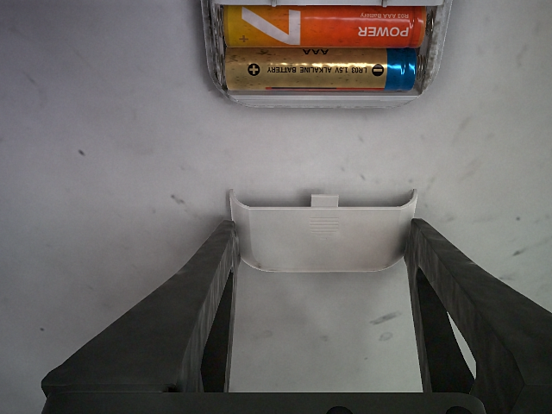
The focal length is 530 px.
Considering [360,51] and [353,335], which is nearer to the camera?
[360,51]

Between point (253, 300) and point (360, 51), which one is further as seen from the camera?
point (253, 300)

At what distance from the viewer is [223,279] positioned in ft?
0.437

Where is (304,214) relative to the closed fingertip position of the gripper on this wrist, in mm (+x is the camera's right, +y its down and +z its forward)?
(-6, -6, -10)

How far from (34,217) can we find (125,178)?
3.5 cm

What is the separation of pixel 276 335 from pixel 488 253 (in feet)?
0.272

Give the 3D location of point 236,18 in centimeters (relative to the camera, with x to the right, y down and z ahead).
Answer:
(-0.8, -4.0, 11.3)

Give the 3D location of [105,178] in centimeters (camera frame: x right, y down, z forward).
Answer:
(-5.0, -0.9, 15.8)

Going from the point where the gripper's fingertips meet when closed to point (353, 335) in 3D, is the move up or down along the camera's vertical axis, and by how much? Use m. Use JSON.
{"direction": "down", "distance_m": 0.040}

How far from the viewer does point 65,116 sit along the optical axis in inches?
5.74

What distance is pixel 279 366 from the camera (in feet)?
0.704

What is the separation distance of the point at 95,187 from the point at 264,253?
5.4 cm

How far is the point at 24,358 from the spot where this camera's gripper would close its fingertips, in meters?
0.137

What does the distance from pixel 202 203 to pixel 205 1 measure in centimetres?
6.4

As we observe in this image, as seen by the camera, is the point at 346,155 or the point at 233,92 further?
the point at 346,155

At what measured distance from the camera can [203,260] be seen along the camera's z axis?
0.416ft

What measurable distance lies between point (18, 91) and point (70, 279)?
7.1cm

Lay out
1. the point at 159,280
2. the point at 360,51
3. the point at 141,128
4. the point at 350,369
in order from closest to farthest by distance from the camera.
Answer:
the point at 360,51 → the point at 141,128 → the point at 159,280 → the point at 350,369

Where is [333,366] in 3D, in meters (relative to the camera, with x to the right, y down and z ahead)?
(0.023, 0.065, 0.214)

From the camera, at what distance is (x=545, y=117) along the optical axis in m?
0.141

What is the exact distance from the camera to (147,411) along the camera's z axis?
81 mm

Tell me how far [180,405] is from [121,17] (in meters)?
0.092

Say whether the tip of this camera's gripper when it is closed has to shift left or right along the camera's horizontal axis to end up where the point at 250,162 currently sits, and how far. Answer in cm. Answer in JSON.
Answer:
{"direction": "left", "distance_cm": 2.2}

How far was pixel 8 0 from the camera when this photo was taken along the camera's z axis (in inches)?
5.01

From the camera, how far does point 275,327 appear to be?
19.9 cm

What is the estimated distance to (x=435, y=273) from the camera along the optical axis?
5.11 inches

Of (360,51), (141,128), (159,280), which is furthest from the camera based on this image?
(159,280)
